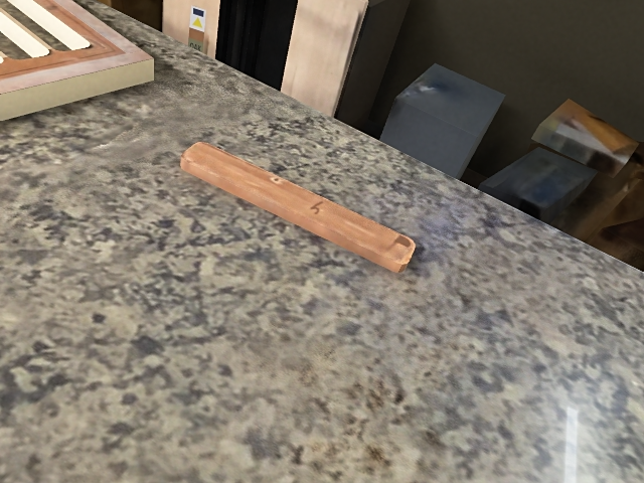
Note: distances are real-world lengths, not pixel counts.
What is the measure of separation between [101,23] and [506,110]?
191.9 cm

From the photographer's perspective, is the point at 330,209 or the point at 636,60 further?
the point at 636,60

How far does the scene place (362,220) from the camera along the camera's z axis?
24.4 centimetres

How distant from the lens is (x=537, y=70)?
1838 mm

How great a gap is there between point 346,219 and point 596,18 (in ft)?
6.07

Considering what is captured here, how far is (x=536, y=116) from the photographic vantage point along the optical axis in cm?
192.8

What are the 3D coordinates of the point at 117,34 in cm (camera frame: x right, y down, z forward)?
(-12.5, -12.6, 30.0)

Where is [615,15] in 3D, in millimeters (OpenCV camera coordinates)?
(977, -752, 1638)

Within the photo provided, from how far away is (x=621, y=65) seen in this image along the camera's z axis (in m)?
1.71

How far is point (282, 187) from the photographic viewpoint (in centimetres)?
24.8

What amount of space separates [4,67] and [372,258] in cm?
20.9

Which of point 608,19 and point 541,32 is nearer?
point 608,19

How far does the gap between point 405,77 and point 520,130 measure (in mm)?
522

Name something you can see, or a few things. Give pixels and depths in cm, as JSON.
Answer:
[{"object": "brown wooden slat", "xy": [310, 217], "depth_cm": 23.7}]

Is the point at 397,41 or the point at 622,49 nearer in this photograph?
the point at 622,49

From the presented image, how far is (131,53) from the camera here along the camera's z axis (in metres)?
0.29

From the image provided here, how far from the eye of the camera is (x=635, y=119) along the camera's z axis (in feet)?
5.83

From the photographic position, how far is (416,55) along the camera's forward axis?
2014mm
